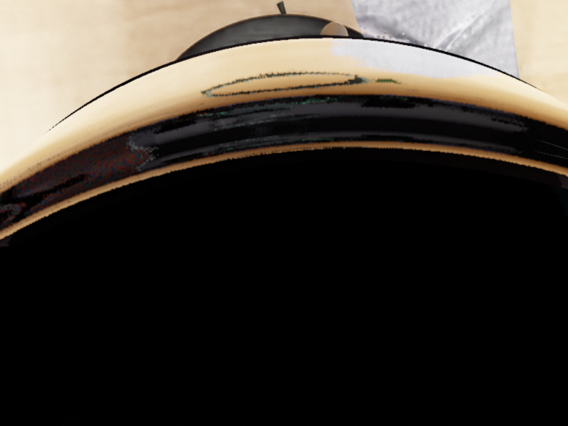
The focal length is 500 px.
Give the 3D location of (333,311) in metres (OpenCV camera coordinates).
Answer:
(0.014, 0.028, 0.143)

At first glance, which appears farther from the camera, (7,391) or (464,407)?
(464,407)

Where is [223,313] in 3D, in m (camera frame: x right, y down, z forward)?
(-0.017, 0.028, 0.138)

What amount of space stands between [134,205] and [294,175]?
4.5 cm

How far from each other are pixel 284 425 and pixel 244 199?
0.06m

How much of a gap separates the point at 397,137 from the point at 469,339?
3.40 inches

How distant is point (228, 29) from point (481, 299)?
0.365 ft

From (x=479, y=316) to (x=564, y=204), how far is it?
41 mm

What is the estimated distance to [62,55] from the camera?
0.16 meters

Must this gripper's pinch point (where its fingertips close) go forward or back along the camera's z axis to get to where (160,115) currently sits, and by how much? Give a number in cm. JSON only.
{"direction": "back", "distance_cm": 4.8}

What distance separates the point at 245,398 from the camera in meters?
0.11

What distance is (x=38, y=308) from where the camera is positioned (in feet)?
0.22

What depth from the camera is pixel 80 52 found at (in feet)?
0.53

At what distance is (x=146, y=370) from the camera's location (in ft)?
0.31

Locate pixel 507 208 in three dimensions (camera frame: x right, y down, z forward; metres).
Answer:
(0.037, -0.001, 0.082)

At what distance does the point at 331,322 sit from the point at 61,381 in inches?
3.31

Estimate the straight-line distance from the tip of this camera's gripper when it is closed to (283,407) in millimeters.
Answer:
44

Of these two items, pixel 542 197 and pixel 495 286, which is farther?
pixel 495 286

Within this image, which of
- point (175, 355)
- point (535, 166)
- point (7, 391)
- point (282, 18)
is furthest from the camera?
point (282, 18)

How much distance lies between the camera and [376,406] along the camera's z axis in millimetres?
103

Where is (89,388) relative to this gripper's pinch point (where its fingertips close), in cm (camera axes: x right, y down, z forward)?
(-3.3, 0.6, 0.7)

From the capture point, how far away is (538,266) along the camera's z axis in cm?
7.6

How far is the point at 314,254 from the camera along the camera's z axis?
0.14 meters

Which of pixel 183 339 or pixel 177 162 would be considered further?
pixel 183 339

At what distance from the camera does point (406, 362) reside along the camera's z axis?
0.11 meters

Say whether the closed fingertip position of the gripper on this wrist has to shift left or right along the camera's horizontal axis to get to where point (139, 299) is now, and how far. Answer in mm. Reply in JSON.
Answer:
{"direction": "left", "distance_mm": 34}

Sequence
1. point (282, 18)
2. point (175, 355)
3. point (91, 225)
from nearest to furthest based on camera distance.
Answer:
point (91, 225) → point (175, 355) → point (282, 18)
